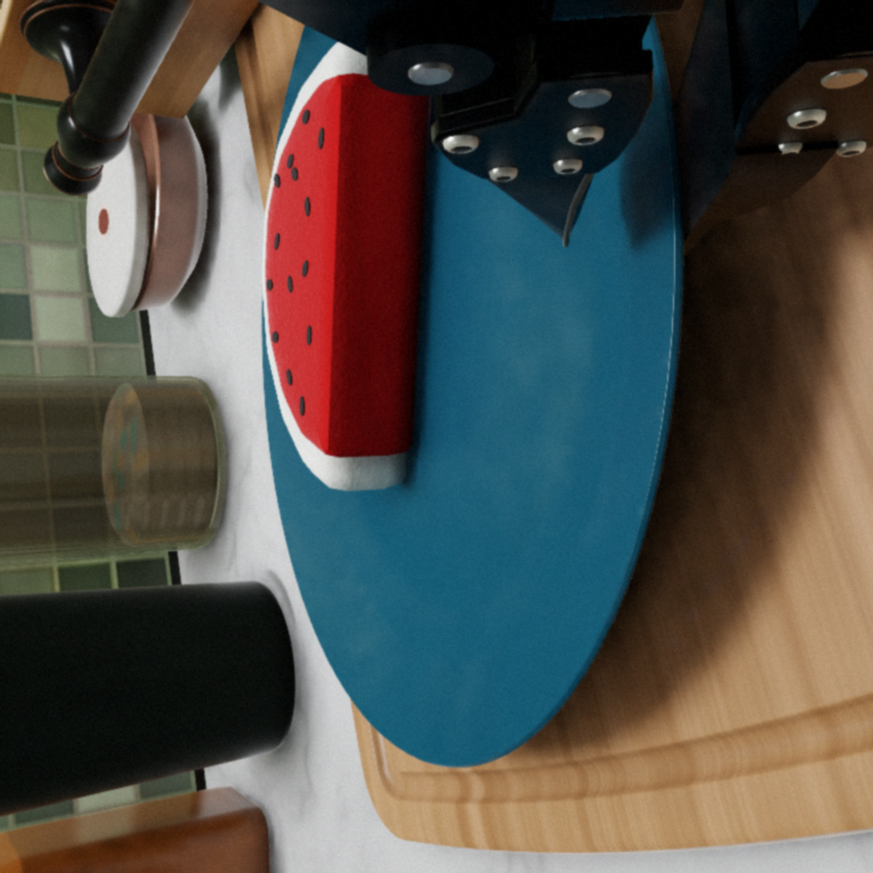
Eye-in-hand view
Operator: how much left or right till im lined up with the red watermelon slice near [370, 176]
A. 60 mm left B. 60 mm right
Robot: A. 60 mm left
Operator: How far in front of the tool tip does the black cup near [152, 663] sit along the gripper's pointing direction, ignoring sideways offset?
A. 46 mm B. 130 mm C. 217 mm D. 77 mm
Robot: C. 217 mm
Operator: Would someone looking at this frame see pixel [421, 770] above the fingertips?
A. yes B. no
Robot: B. no
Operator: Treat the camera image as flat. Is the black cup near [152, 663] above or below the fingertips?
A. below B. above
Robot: A. below
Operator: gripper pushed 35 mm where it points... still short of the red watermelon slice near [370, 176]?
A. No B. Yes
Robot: B. Yes
